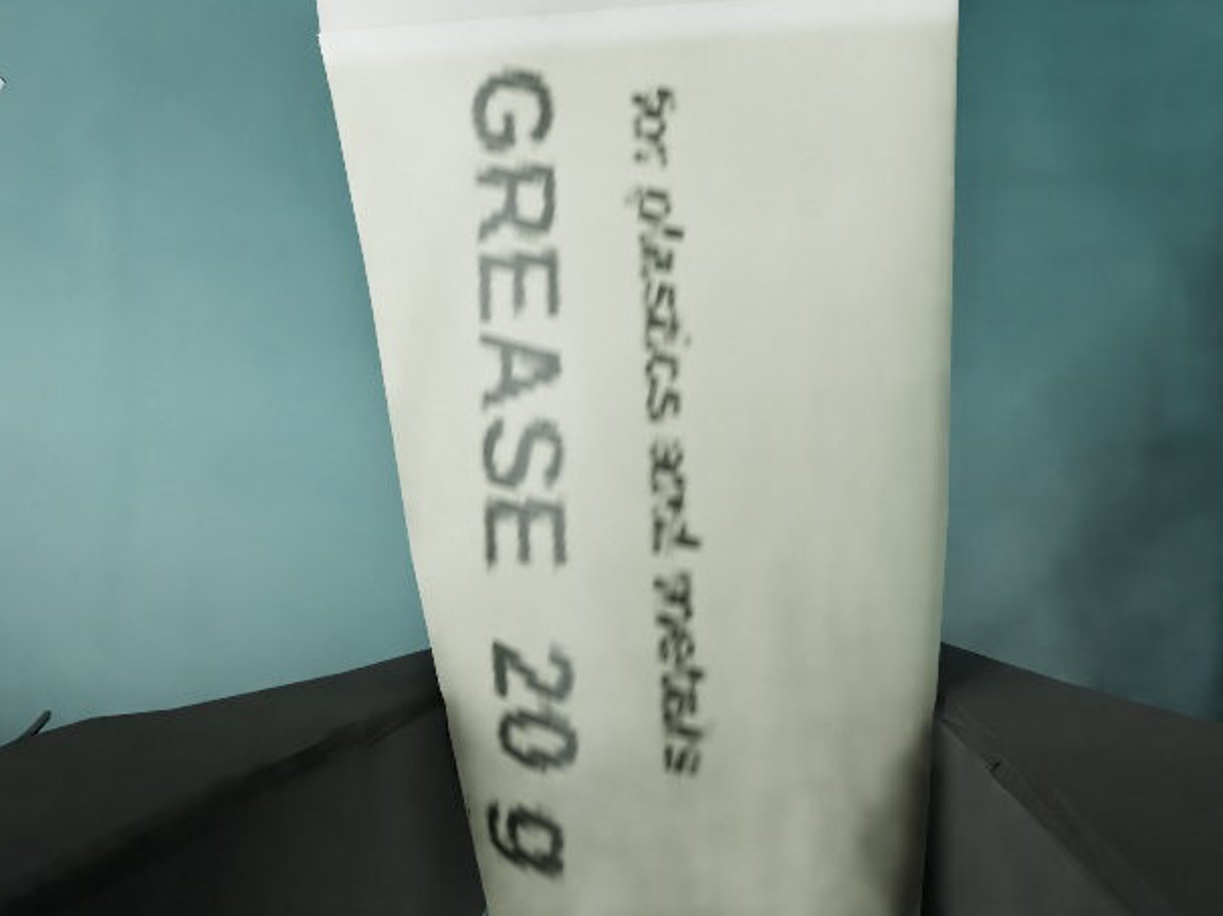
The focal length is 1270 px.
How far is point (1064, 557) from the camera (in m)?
0.108
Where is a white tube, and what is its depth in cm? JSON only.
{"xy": [564, 303], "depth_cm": 6.0}
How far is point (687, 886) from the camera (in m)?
0.058
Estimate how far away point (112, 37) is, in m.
0.095
